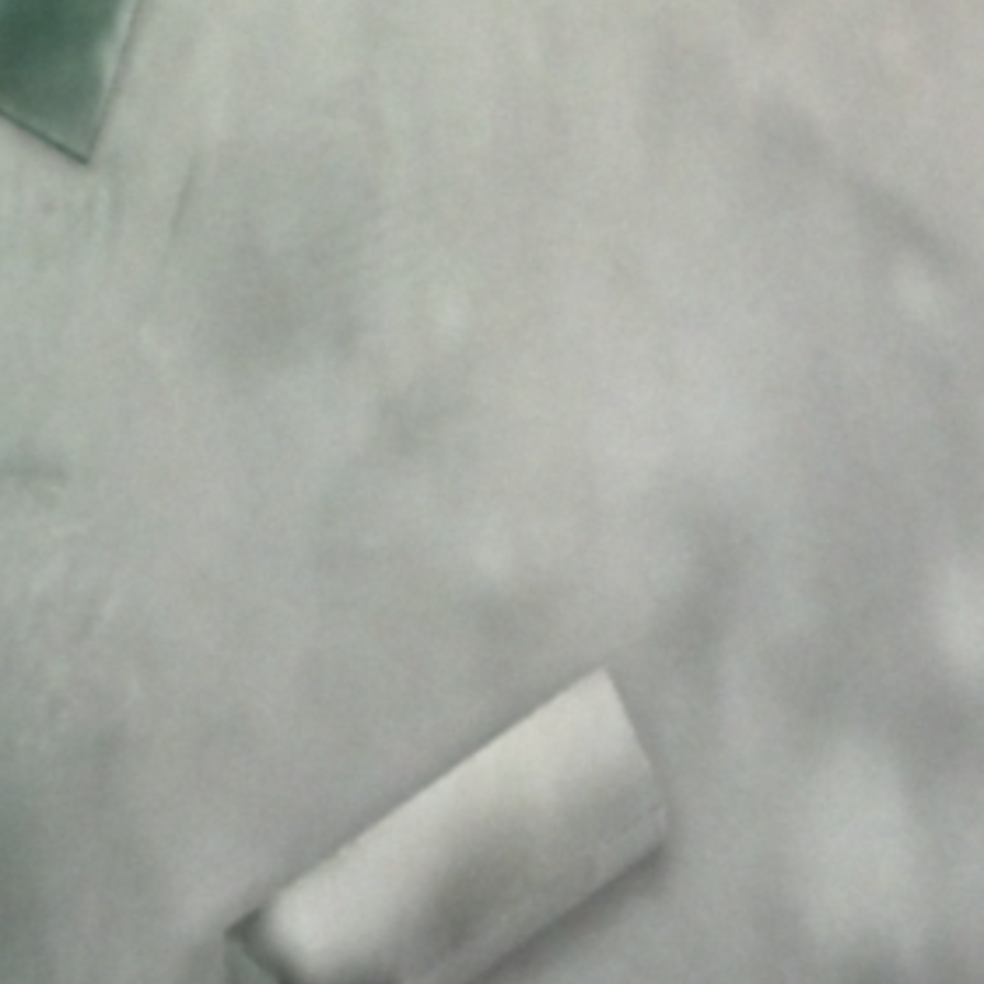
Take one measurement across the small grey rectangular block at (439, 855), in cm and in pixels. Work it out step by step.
Physical span ≈ 6.6 cm
Edges: (402, 802), (508, 952)
Span in the image = sqrt((508 - 402)^2 + (952 - 802)^2) = 184 px
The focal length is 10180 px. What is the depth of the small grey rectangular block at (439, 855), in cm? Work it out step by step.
Distance from the camera = focal length * physical span / span in the image = 10180 * 6.6 / 184 = 365.2 cm
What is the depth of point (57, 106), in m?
3.83
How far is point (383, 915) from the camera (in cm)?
364.6
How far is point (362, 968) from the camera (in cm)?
363.7
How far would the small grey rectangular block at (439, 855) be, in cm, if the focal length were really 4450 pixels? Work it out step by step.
Distance from the camera = focal length * physical span / span in the image = 4450 * 6.6 / 184 = 159.6 cm
